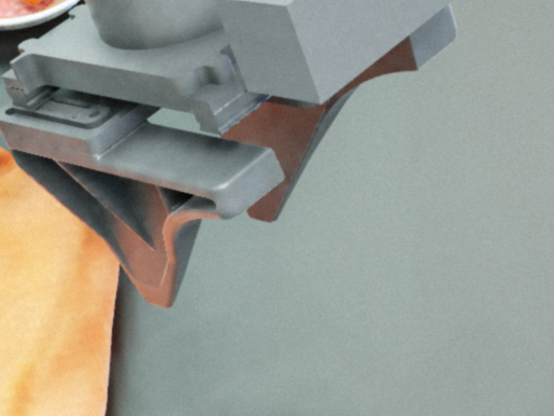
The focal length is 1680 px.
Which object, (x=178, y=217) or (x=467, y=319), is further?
(x=467, y=319)

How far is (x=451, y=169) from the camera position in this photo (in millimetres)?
666

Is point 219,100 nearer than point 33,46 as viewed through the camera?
Yes

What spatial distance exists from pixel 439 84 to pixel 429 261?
0.320ft

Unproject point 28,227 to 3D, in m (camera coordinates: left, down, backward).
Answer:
(0.089, 0.007, -0.606)

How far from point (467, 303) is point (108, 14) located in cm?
22.1

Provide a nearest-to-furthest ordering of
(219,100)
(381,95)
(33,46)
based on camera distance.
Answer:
(219,100) → (33,46) → (381,95)

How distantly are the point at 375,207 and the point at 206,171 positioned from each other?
8.96 inches

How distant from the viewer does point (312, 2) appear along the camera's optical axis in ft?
1.21

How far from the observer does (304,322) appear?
61.5cm

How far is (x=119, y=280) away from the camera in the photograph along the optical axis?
0.63m

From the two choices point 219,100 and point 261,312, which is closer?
point 219,100

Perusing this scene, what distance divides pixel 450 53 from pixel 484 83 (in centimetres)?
2.3

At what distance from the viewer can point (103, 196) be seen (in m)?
0.49

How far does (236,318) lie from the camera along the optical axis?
61.7 cm

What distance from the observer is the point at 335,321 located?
2.016 feet

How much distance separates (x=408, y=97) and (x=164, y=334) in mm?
156

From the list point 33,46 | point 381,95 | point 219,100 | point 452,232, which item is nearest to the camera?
point 219,100

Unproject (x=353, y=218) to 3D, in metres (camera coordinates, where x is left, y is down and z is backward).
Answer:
(-0.030, 0.004, -0.649)

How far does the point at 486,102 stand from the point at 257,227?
116 mm

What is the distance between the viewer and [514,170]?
0.66m

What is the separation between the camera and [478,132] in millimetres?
680

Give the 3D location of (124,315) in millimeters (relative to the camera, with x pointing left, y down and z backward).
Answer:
(56, 39, -619)
